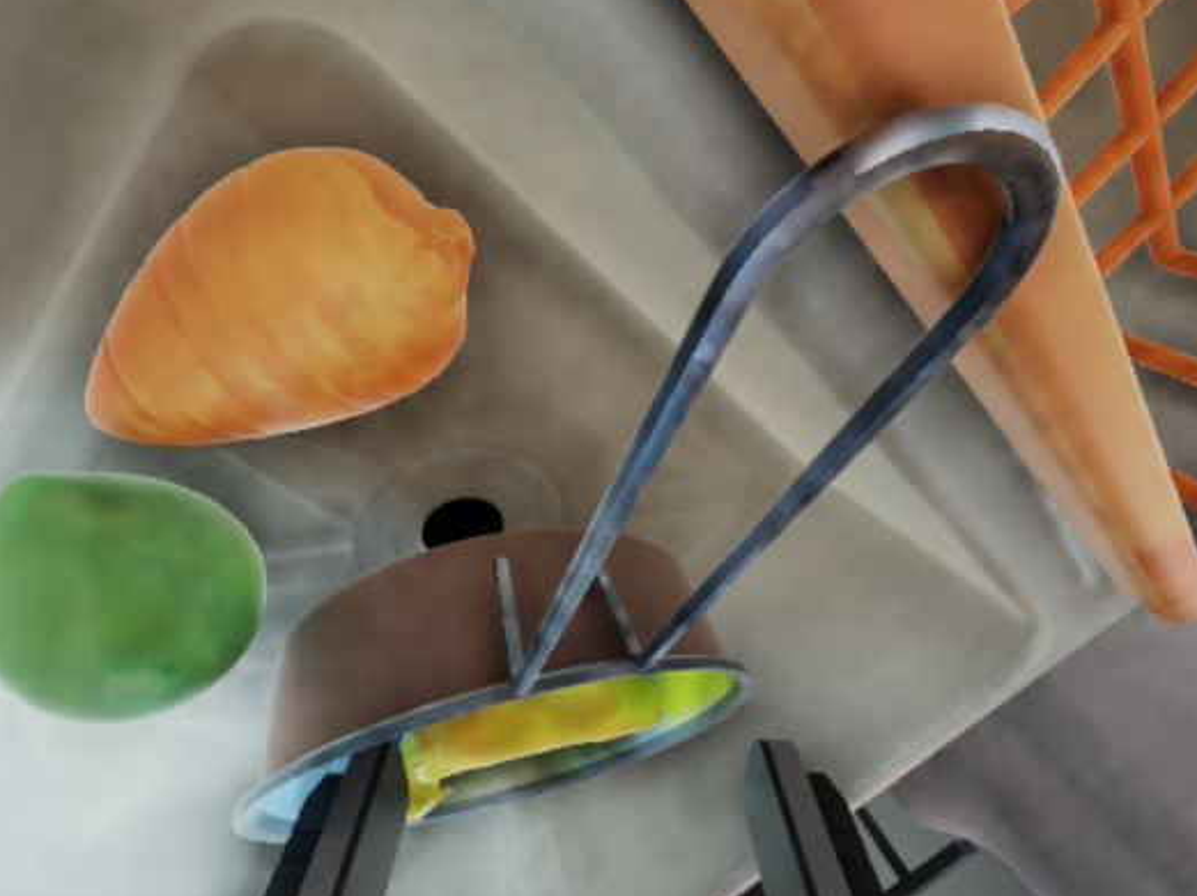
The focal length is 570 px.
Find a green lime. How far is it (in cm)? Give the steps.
Location: (150, 635)
Edges: (110, 725), (120, 473)
Size in pixels = √((120 − 110)² + (725 − 473)²) = 252 px
Actual size ≈ 3.5 cm
Depth = focal length × actual size ÷ size in pixels = 570 × 3.5 ÷ 252 = 7.9 cm
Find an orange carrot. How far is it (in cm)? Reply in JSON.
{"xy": [350, 240], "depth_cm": 6.1}
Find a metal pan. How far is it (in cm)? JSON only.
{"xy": [547, 589], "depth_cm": 8.8}
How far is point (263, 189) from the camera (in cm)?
6.1
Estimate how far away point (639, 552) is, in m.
0.103
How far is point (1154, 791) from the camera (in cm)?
15.6
